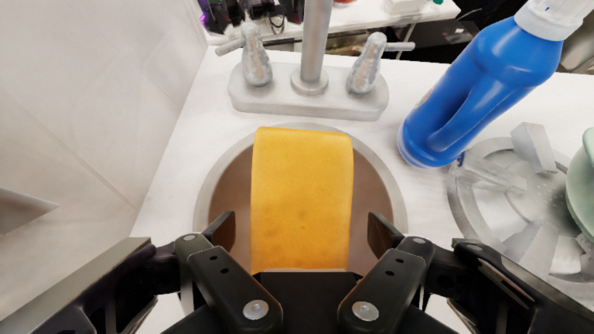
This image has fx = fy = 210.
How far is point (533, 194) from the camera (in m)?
0.16
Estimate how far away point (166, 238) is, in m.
0.15
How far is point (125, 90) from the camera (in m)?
0.14
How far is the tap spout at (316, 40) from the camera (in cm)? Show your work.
Physical size ≈ 1.9 cm
Opposite edges: (302, 39), (326, 42)
Size in the image = sqrt((326 - 302)^2 + (42 - 39)^2) = 24 px
Depth = focal length * physical size / size in the image = 210 * 1.9 / 24 = 16.6 cm
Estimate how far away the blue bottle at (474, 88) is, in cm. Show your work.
Physical size ≈ 4.3 cm
Opposite edges: (452, 63), (498, 116)
Size in the image = sqrt((498 - 452)^2 + (116 - 63)^2) = 70 px
Depth = focal length * physical size / size in the image = 210 * 4.3 / 70 = 12.9 cm
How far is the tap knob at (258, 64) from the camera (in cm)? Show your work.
Physical size ≈ 4.5 cm
Opposite edges: (236, 39), (271, 80)
Size in the image = sqrt((271 - 236)^2 + (80 - 39)^2) = 54 px
Depth = focal length * physical size / size in the image = 210 * 4.5 / 54 = 17.5 cm
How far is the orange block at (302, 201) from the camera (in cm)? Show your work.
Physical size ≈ 5.5 cm
Opposite edges: (250, 200), (351, 203)
Size in the image = sqrt((351 - 250)^2 + (203 - 200)^2) = 101 px
Depth = focal length * physical size / size in the image = 210 * 5.5 / 101 = 11.4 cm
